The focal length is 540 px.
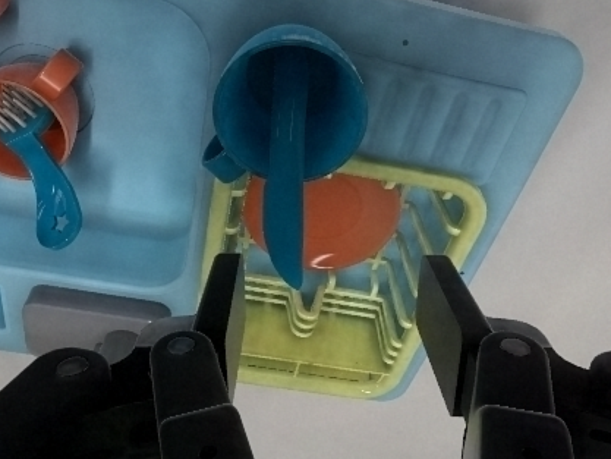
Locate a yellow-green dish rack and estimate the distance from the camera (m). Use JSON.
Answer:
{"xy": [306, 339], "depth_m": 0.362}

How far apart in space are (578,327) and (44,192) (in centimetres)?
44.9

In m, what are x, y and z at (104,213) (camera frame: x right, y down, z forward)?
(-0.134, -0.011, 0.354)

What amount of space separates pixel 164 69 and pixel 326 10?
0.115 m

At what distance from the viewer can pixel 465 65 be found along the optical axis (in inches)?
9.28

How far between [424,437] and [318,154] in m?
0.469

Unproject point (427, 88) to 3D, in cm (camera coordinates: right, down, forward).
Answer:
(5.4, -6.3, 24.1)

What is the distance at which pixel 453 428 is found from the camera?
58.5cm

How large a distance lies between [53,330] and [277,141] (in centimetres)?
19.6

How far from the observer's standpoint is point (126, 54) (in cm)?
29.1

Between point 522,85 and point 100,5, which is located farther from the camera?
point 100,5

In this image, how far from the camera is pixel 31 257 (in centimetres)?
31.6

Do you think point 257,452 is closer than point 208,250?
No

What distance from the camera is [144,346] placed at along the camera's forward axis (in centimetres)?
10.7

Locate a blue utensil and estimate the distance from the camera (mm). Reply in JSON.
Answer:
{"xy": [290, 204], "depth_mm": 214}

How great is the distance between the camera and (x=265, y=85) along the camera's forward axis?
0.235 meters

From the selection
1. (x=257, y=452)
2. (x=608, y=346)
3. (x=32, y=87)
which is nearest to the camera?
(x=32, y=87)

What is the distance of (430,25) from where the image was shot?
225mm

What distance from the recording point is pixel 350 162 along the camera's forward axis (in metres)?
0.256
